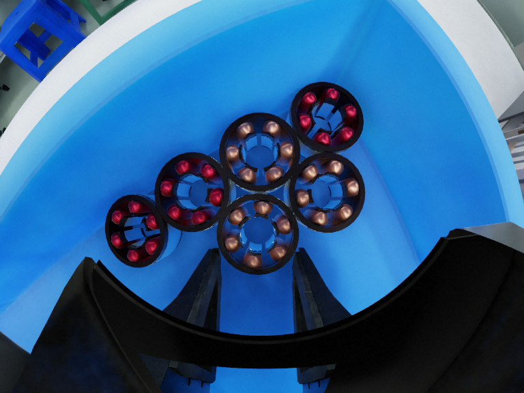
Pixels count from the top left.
fingertip-to-spot at pixel <271, 156> distance (cm): 5.3
the spot at pixel <184, 244> depth along approach from fingertips (cm): 0.8
fingertip distance (the spot at pixel <366, 195>) (cm): 6.9
